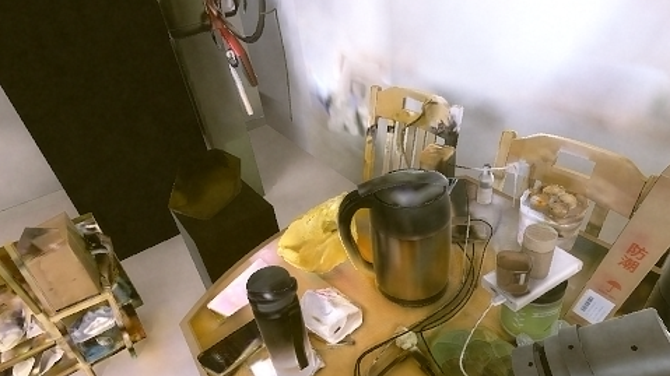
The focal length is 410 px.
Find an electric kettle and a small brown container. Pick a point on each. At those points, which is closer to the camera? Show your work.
Electric kettle: pixel (397, 225), depth: about 70.2 cm
Small brown container: pixel (514, 281), depth: about 61.5 cm
Compare the depths: 61.5 < 70.2
Closer to the camera: small brown container
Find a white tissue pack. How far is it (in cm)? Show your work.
Position in the image: (330, 323)
Opposite edges: (303, 295), (352, 329)
Apparent span = sqrt((352 - 303)^2 + (329 - 295)^2) = 60 px
True span: about 11.1 cm
Distance from the camera = focal length * true span / apparent span = 410 * 11.1 / 60 = 75.8 cm
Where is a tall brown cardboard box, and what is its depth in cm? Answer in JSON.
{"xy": [662, 225], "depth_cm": 51.4}
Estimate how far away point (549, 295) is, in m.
0.65
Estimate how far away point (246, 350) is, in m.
0.76
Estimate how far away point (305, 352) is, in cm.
65.9
